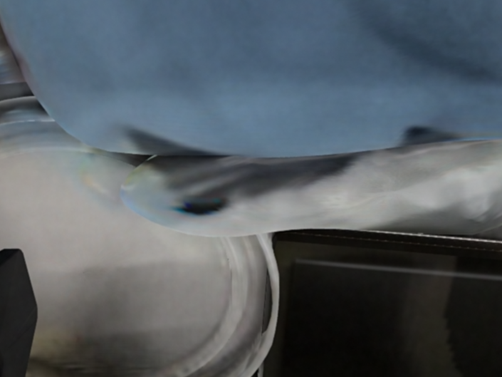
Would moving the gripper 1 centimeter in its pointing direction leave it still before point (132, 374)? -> yes
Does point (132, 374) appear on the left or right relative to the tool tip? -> left
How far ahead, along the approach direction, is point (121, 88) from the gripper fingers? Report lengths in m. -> around 0.019 meters
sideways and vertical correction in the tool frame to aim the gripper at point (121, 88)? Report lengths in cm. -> left: 3.1 centimeters, up: 2.2 centimeters
